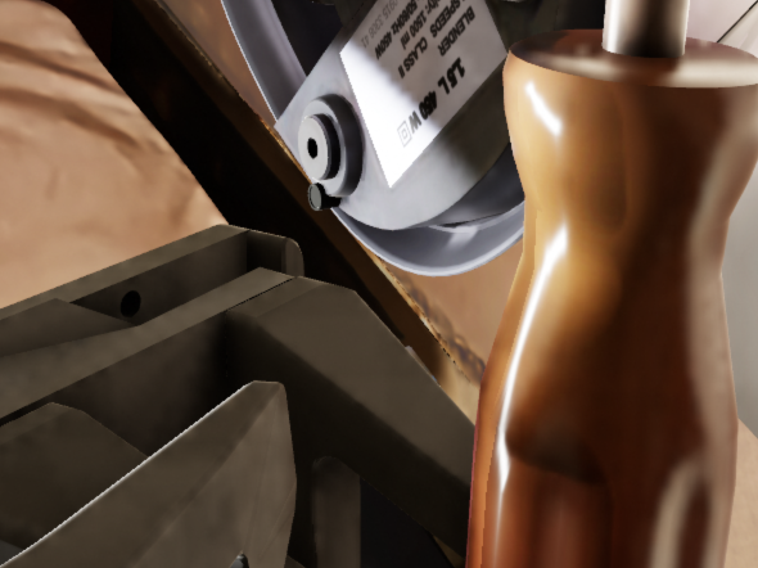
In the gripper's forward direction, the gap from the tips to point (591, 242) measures 8 mm.
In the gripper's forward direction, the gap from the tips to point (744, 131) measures 11 mm.
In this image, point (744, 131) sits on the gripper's right.
